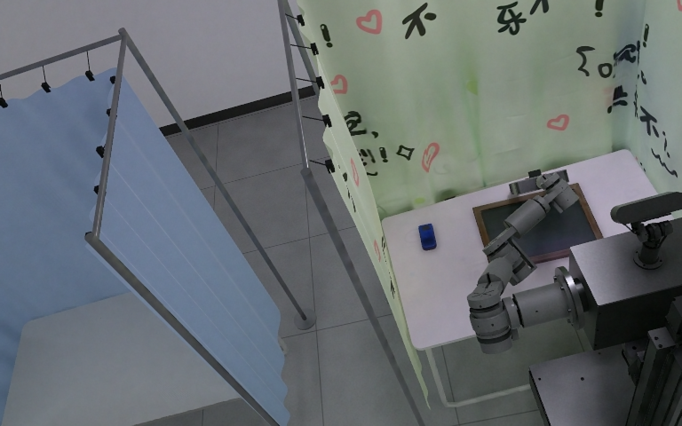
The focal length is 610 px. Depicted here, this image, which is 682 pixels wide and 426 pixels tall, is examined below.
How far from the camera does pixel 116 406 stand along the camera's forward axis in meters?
2.26

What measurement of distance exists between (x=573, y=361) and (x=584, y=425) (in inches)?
9.30

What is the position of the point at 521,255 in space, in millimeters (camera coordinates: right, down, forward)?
(552, 129, 1873)

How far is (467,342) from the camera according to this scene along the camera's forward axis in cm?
285.4

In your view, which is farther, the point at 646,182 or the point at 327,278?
the point at 327,278

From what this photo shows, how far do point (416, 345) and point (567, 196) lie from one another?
0.70m

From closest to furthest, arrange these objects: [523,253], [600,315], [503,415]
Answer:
[600,315] < [523,253] < [503,415]

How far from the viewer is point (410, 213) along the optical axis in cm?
246.0

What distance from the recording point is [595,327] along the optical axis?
154.1cm

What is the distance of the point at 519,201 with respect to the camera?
233.9 centimetres

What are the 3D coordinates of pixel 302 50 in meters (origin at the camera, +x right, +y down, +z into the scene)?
(-0.122, -0.515, 1.936)

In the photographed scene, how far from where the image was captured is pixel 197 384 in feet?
7.33

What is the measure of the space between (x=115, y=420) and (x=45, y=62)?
1.27 m

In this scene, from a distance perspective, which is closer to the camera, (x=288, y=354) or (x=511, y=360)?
(x=511, y=360)

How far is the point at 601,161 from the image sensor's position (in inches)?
93.34

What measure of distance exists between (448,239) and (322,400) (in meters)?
1.06

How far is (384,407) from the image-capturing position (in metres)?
2.77

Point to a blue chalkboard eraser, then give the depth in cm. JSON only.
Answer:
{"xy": [429, 231], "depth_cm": 235.7}
